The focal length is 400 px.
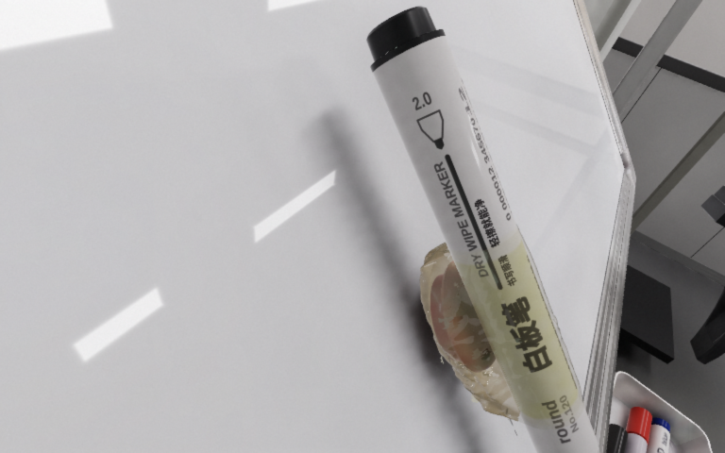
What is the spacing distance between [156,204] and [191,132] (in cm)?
1.4

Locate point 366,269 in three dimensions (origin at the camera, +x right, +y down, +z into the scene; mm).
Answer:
(1, 10, 95)

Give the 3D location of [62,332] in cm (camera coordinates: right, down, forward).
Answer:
(-3.8, 1.3, 5.1)

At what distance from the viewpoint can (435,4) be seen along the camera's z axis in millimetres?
153

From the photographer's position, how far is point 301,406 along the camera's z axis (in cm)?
7.5

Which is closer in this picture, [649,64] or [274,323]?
[274,323]

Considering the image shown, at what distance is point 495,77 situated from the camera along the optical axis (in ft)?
0.61

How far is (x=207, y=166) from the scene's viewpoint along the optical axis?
0.07 meters

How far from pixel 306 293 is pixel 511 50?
0.624ft

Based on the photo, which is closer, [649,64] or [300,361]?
[300,361]

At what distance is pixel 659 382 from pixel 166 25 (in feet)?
5.56

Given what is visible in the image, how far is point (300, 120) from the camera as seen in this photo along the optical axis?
3.49 inches

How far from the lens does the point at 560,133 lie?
25.4 centimetres

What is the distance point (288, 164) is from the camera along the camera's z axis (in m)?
0.08

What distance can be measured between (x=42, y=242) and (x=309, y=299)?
4.4 cm

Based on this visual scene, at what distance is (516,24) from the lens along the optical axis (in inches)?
9.00
